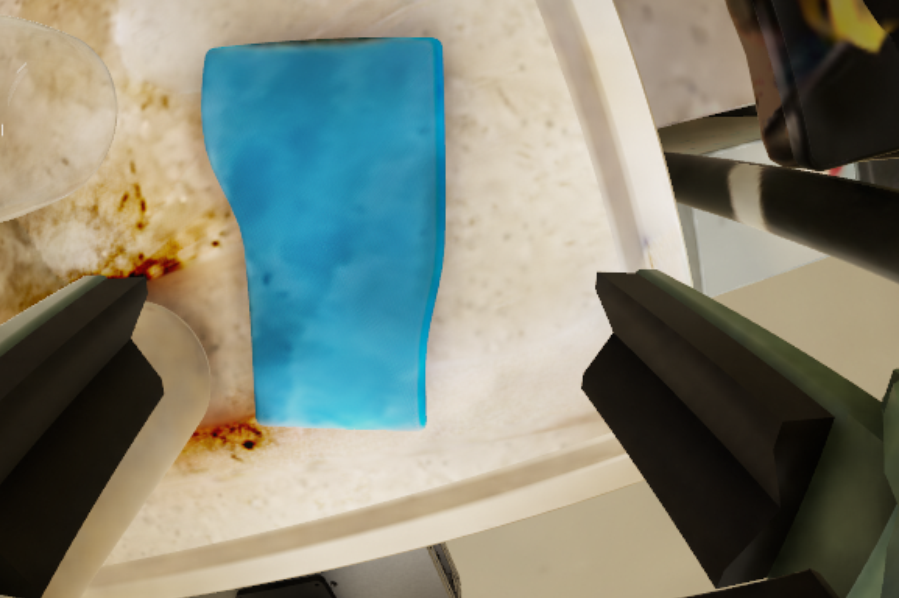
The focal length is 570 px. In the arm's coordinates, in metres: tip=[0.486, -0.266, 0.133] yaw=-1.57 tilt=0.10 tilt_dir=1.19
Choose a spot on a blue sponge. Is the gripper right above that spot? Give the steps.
Blue sponge: at (346, 235)
Going straight down, the gripper lands at: (391, 240)
Gap right in the picture ≈ -0.014 m
Gap up in the picture ≈ 0.002 m
Picture right, in the arm's axes = (cos(yaw), sin(yaw)) = (cos(-1.57), sin(-1.57)) = (0.001, -1.000)
Picture up, in the arm's axes = (-sin(yaw), cos(yaw)) = (1.000, 0.001)
Move = gap right × picture right + gap up × picture up = -0.014 × (0.001, -1.000) + 0.002 × (1.000, 0.001) = (0.002, 0.014) m
Target = tip + move = (0.486, -0.266) + (0.002, 0.014) = (0.488, -0.252) m
Length of the move = √(0.002² + 0.014²) = 0.014 m
Lined up (within 0.02 m)? 0.014 < 0.02, so yes
